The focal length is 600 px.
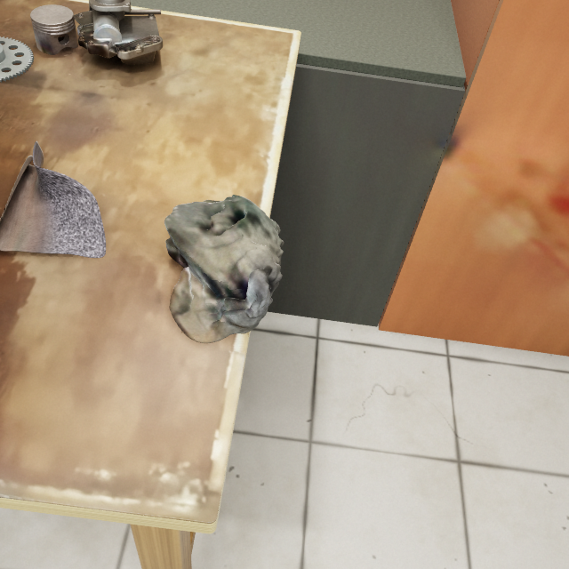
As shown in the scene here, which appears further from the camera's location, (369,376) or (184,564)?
(369,376)

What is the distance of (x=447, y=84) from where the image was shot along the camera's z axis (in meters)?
0.936

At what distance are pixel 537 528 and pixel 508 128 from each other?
2.426 ft

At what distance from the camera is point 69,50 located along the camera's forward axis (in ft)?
2.530

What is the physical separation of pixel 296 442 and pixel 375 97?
2.190 feet

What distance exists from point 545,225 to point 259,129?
25.80 inches

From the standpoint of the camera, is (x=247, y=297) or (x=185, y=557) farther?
(x=185, y=557)

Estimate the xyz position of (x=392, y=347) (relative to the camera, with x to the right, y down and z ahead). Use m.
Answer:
(0.246, 0.143, 1.370)

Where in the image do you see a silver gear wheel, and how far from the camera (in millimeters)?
(28, 56), 745 millimeters

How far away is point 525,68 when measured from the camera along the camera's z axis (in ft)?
2.902

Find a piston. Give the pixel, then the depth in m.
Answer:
[47, 32], 0.739 m

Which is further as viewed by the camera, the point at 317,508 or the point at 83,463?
the point at 317,508

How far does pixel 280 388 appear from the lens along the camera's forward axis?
126.8 cm

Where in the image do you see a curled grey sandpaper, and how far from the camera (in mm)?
(26, 223), 565 mm

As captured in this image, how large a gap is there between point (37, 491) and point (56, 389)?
0.079 meters

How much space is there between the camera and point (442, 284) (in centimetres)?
125.5

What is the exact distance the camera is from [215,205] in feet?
1.746

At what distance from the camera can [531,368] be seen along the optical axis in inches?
54.00

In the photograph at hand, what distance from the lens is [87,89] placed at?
72.0cm

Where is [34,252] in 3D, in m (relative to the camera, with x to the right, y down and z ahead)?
(-0.225, -0.029, 0.541)
